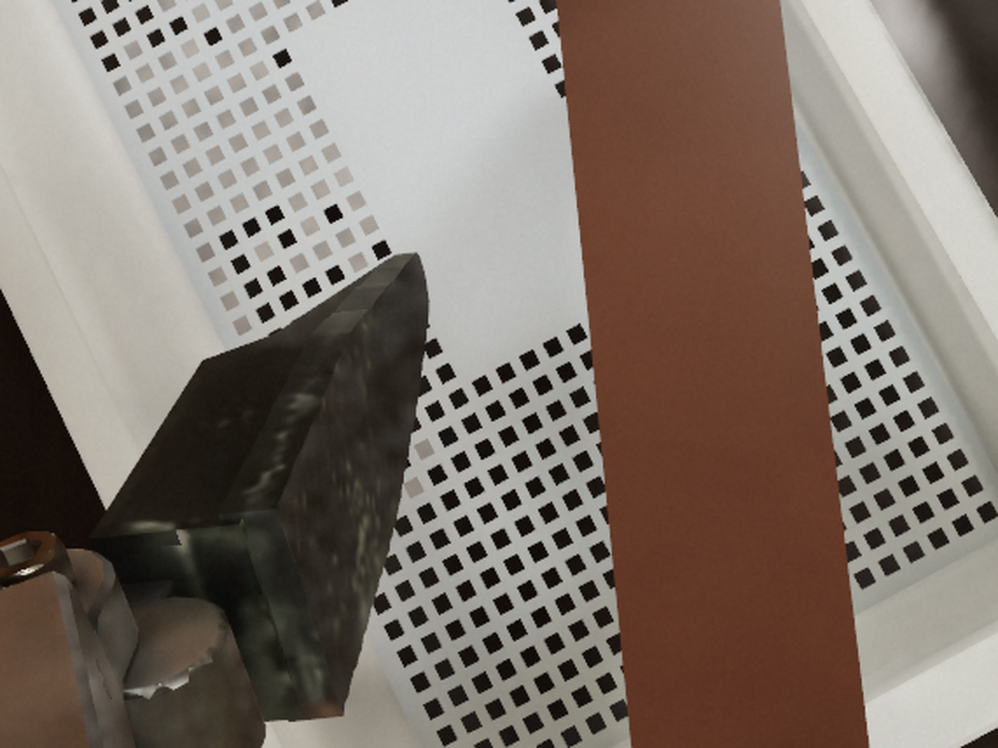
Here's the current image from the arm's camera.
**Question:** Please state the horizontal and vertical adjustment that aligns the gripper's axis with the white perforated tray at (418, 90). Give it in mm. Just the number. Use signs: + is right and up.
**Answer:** (-94, -73)

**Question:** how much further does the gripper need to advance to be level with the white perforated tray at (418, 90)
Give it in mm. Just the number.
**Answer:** 313

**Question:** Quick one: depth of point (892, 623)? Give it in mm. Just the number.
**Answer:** 405

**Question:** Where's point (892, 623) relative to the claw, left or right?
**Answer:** right

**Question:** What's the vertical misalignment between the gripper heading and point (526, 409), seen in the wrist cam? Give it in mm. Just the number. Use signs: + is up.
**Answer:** -176

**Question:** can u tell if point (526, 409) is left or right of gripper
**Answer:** left

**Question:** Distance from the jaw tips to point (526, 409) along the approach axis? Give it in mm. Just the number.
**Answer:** 246

